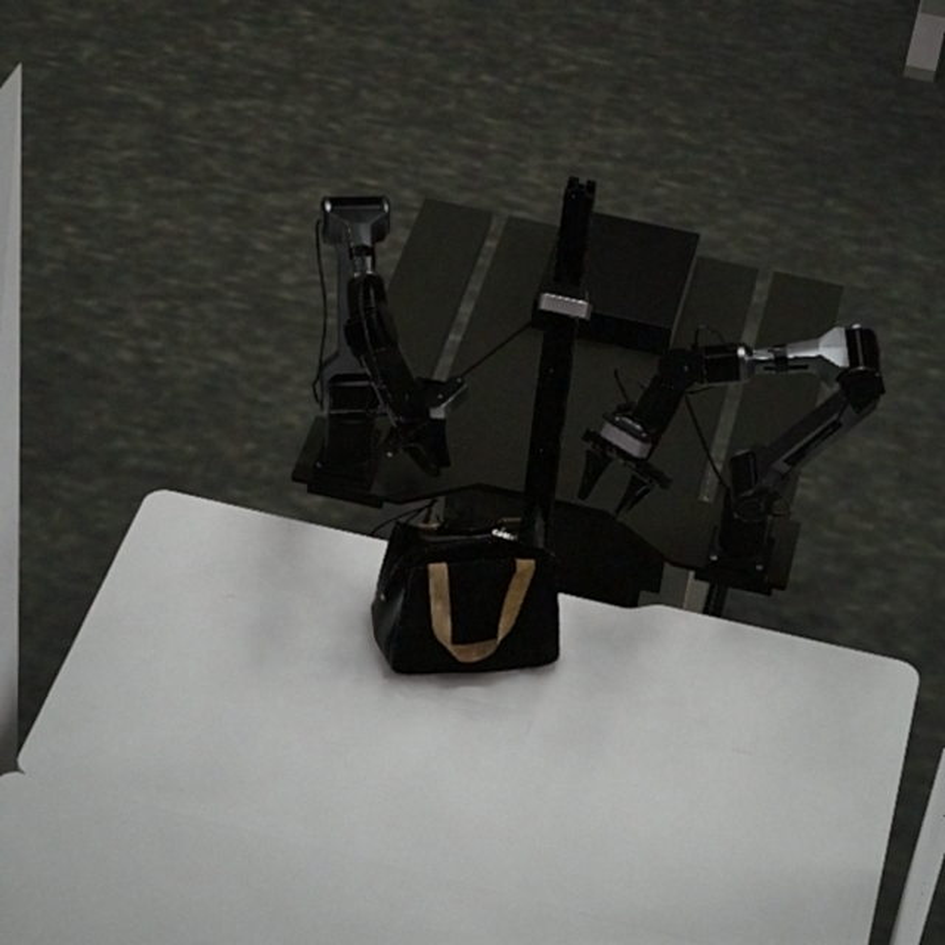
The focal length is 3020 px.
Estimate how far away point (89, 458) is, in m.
5.691
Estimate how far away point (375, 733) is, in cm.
424.3
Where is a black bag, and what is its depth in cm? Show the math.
Pixel: (442, 595)
Endpoints: (458, 528), (473, 673)
Apparent size = √((473 - 458)² + (673 - 528)²) = 146 px
Real size ≈ 21.1 cm
Depth = focal length × real size / apparent size = 3020 × 21.1 / 146 = 436.5 cm
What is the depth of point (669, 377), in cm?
422.0
